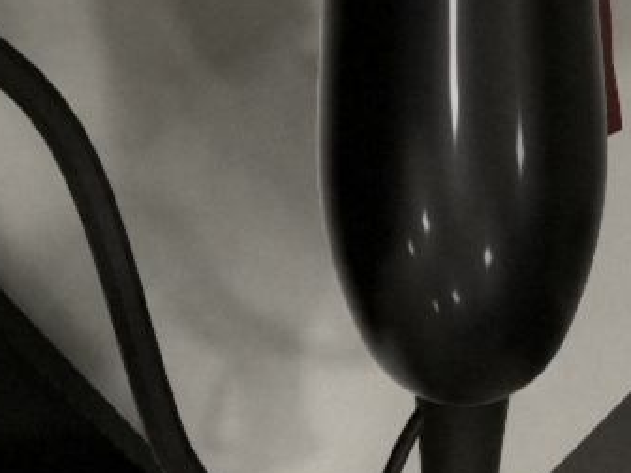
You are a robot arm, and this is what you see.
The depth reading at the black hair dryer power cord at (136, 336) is 14 cm.
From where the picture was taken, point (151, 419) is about 14 cm away.
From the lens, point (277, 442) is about 22 cm away.
